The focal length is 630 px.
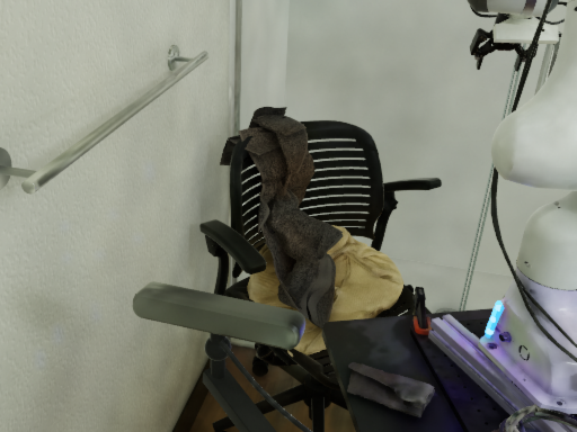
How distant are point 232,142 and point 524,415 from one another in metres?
0.946

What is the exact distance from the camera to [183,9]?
1339mm

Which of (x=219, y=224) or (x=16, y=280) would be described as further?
(x=219, y=224)

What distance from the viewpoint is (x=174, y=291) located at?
0.636 m

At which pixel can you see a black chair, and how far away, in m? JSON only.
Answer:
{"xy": [382, 203], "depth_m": 1.732}

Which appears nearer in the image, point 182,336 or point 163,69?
point 163,69

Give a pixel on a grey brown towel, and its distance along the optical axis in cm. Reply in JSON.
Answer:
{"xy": [268, 126], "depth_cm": 155.9}

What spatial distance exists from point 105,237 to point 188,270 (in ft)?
1.718

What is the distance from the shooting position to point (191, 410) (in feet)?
6.017

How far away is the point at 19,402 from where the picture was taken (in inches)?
36.94

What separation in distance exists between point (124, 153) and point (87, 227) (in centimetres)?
17.2

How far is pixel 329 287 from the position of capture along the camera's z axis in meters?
1.516

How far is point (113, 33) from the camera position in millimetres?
1052

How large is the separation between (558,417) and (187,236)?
3.274 feet

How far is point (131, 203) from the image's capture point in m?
1.226

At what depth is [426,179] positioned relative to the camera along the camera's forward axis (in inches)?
63.21

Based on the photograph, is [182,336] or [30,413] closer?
[30,413]

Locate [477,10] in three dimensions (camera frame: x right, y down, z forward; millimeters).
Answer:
(387, -422, 1285)

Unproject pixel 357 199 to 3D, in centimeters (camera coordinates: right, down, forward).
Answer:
(19.1, -4.5, 173.0)
